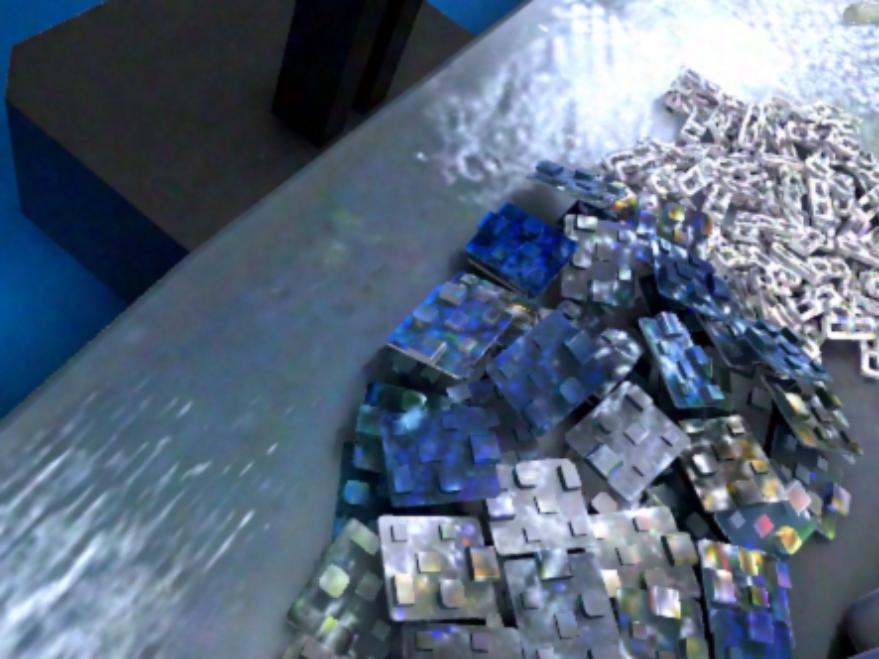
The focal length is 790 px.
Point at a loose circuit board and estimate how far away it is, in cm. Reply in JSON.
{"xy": [461, 574], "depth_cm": 20.3}
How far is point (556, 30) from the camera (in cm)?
36.1
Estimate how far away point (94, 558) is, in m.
0.192
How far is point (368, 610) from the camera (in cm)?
19.8
